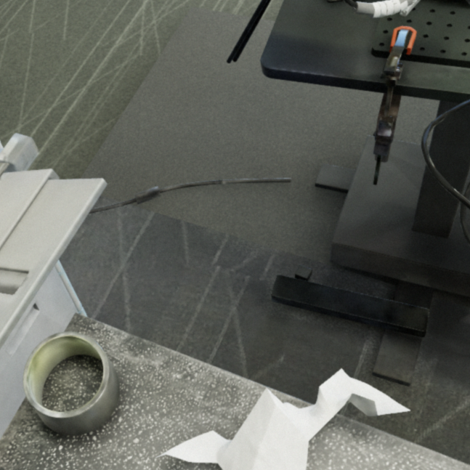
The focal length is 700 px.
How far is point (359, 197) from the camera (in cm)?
166.3
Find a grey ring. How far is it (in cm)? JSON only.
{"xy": [33, 389], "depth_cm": 66.6}
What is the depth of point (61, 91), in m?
2.228
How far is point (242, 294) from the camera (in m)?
1.695
